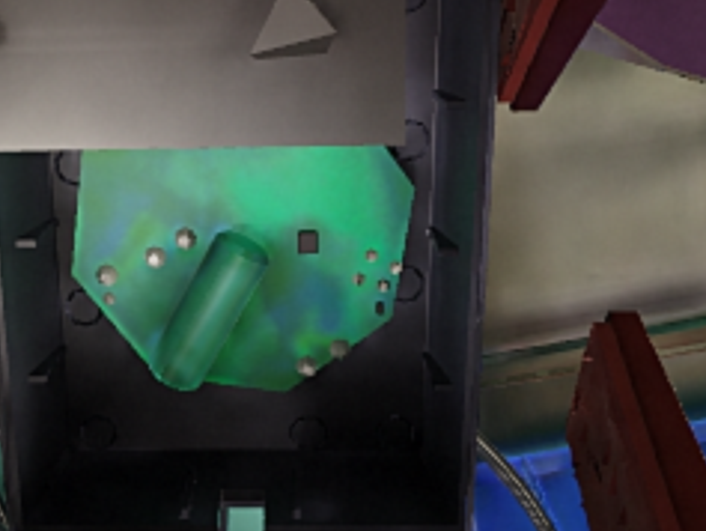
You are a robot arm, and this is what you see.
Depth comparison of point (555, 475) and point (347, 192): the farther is point (555, 475).
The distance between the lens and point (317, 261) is 7 inches.
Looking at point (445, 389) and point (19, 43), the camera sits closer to point (19, 43).
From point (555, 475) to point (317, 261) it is 15 inches.
